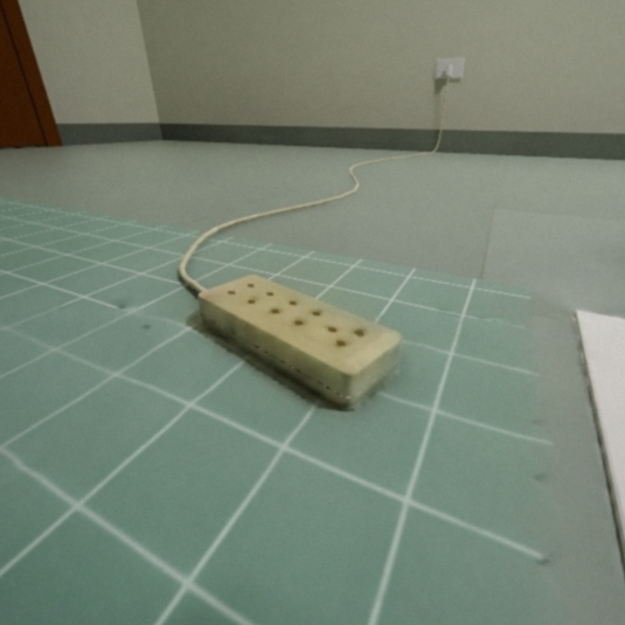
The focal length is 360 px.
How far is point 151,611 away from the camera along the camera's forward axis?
11.7 centimetres

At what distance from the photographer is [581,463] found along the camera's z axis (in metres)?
0.158

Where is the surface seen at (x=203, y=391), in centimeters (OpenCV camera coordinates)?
(-6.0, 4.4, 20.8)

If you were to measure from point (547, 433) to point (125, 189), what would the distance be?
84.7 centimetres

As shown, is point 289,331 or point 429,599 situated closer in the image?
point 429,599

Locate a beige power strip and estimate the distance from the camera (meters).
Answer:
(291, 339), 0.207 meters

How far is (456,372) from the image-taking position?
0.712ft

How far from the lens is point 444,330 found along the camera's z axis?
260 millimetres

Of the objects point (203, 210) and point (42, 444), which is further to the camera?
point (203, 210)

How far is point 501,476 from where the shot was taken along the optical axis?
0.153m

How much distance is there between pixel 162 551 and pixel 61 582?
0.031 meters

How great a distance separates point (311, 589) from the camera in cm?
12.0

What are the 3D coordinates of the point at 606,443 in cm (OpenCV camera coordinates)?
(13.9, 6.2, 16.3)

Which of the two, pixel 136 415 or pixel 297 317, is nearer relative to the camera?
pixel 136 415

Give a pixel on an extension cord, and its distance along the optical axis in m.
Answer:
(195, 284), 0.319 m

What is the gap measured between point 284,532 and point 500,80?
186.9 centimetres

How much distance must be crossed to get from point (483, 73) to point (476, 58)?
0.206ft

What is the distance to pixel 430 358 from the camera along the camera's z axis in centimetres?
23.0

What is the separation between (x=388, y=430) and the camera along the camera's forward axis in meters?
0.178
